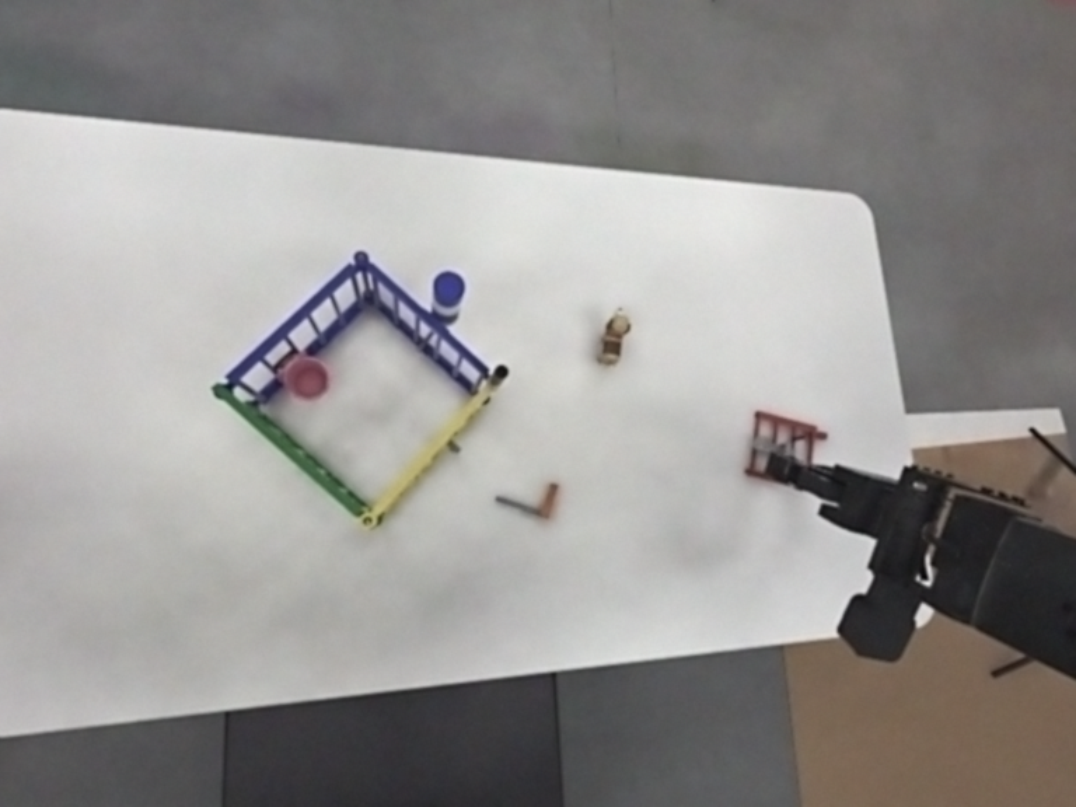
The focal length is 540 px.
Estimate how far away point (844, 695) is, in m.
1.48
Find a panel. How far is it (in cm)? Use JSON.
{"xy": [320, 478], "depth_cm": 45.0}
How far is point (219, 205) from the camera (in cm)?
58.2
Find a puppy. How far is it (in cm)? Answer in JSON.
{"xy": [612, 339], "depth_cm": 62.0}
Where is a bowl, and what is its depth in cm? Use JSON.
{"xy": [297, 377], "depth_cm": 53.7}
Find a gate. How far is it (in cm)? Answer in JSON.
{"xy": [428, 454], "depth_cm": 47.3}
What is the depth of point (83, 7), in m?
1.38
